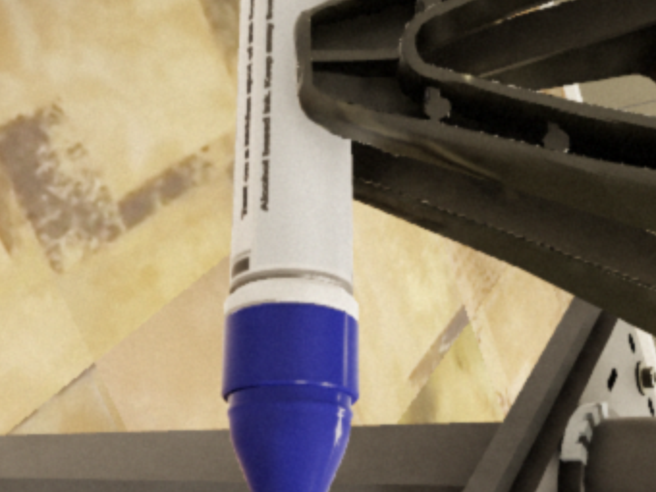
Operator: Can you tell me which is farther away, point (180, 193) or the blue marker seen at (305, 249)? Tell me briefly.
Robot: Probably point (180, 193).
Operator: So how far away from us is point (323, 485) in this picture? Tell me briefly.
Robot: It's roughly 10.0 cm from the lens.
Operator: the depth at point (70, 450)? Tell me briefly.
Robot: It's about 54.5 cm away.
